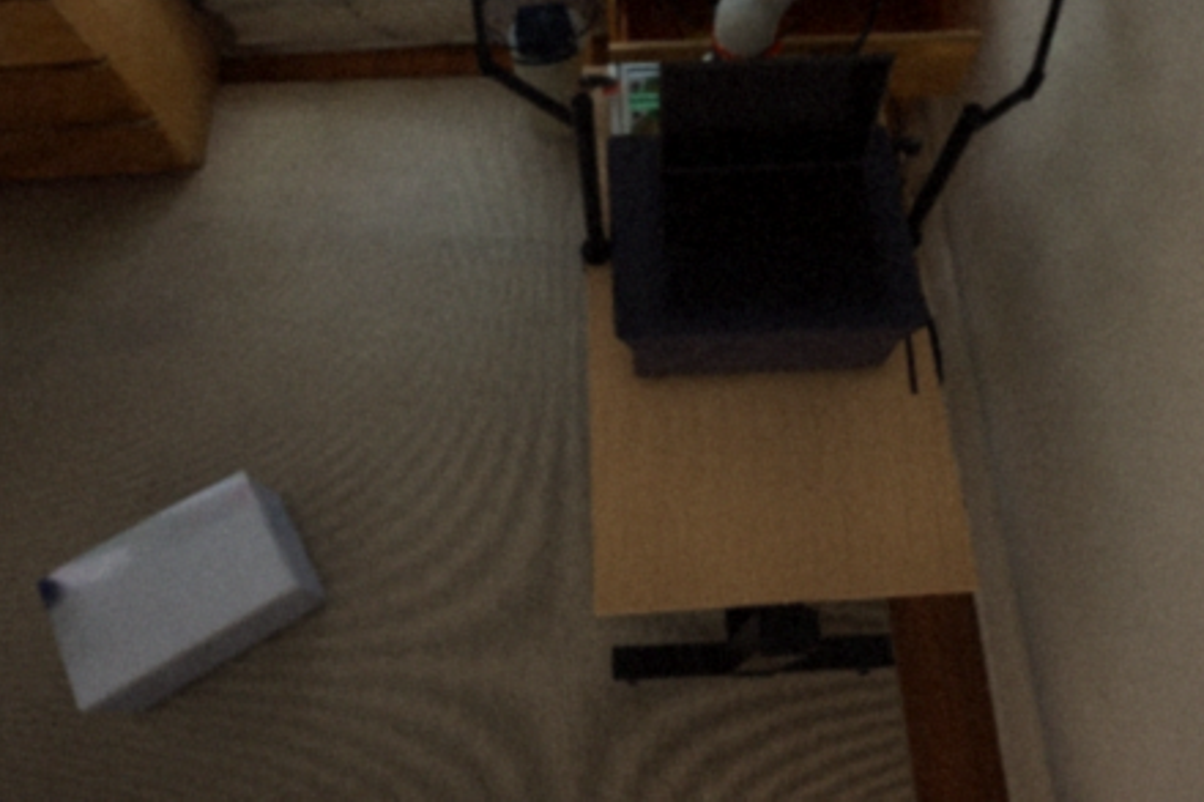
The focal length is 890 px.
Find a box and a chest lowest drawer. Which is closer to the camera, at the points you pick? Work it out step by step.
Box: pixel (176, 567), depth: about 191.2 cm
Chest lowest drawer: pixel (75, 143), depth: about 243.3 cm
Comparison: 191.2 < 243.3
Closer to the camera: box
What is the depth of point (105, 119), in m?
2.345
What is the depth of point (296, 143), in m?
2.655
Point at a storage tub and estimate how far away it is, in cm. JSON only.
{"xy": [783, 346], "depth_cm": 145.2}
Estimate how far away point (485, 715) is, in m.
2.002
